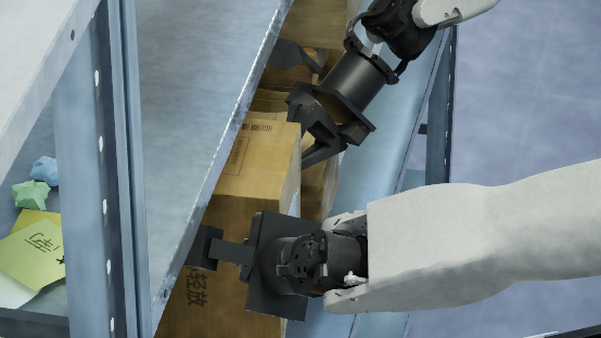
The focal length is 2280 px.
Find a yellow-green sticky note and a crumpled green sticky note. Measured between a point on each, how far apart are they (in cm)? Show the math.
Yellow-green sticky note: pixel (36, 255), depth ~ 196.4 cm
Crumpled green sticky note: pixel (25, 193), depth ~ 202.5 cm
Gap in the image plane ~ 5.6 cm
Depth gap = 202.5 - 196.4 = 6.1 cm
Distance = sqrt(gap in the image plane**2 + depth gap**2) = sqrt(5.6**2 + 6.1**2) = 8.3 cm
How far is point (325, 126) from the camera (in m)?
2.500
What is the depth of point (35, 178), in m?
2.062
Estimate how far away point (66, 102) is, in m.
1.675
